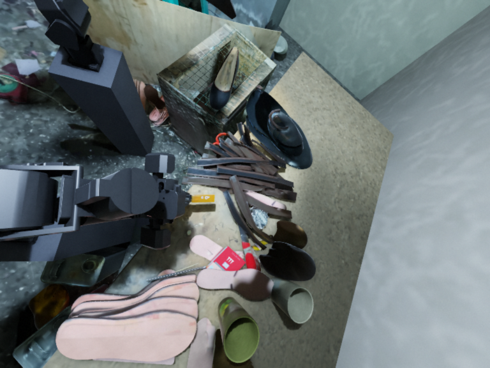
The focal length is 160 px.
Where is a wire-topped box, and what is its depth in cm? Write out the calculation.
Location: (185, 122)
Opposite edges: (174, 132), (244, 35)
Apparent size = √((244 - 174)² + (132 - 35)²) = 120 px
Actual size ≈ 58.1 cm
Depth = focal length · actual size / apparent size = 160 · 58.1 / 120 = 77.5 cm
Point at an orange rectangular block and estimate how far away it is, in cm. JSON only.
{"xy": [193, 197], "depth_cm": 40.7}
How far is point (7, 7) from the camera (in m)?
0.924
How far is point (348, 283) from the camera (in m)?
0.567
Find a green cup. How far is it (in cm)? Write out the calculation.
Location: (245, 345)
Opposite edges: (220, 332), (257, 325)
Apparent size = √((257 - 220)² + (332 - 325)²) = 38 px
Actual size ≈ 7.5 cm
Depth = focal length · actual size / apparent size = 160 · 7.5 / 38 = 31.6 cm
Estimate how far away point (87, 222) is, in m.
0.217
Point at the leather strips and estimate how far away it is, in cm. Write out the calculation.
Location: (256, 197)
Opposite edges: (261, 210), (267, 180)
Apparent size = √((267 - 261)² + (210 - 180)²) = 31 px
Actual size ≈ 9.8 cm
Depth = focal length · actual size / apparent size = 160 · 9.8 / 31 = 50.6 cm
